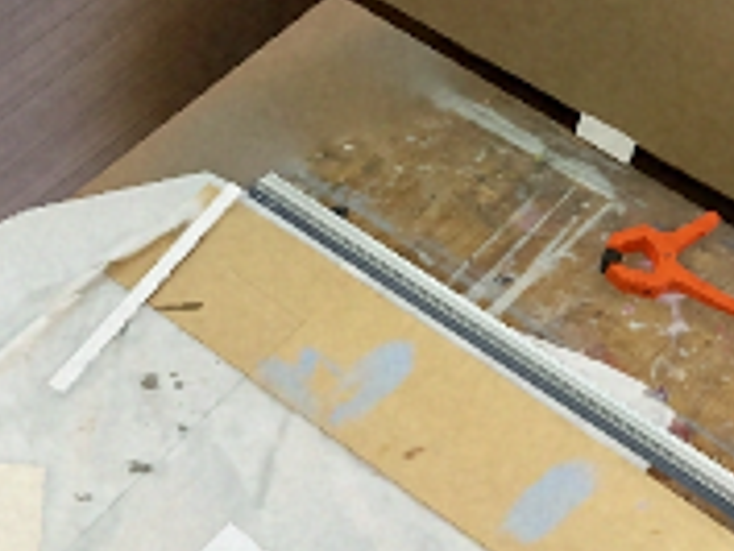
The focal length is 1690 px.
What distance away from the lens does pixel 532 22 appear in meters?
3.110

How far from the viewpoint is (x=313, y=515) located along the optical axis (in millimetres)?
1734

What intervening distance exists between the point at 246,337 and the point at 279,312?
51 millimetres

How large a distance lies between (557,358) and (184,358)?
0.407 m

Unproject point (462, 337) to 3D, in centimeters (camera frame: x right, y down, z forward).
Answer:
(10.3, 6.9, 189.3)

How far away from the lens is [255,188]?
1996mm

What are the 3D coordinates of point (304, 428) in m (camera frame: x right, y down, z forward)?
(-0.066, 0.162, 1.799)

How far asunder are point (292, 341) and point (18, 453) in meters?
0.327

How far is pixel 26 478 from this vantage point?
1.721m

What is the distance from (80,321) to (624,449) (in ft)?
1.963

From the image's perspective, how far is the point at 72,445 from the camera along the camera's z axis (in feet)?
5.762

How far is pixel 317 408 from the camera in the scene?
1.813 m

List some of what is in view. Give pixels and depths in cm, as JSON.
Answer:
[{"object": "tan rectangular board", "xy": [470, 445], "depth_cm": 180.4}, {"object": "orange spring clamp", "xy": [648, 283], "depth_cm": 193.7}]

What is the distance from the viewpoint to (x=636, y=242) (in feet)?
6.570

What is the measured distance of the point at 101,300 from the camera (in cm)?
187.8
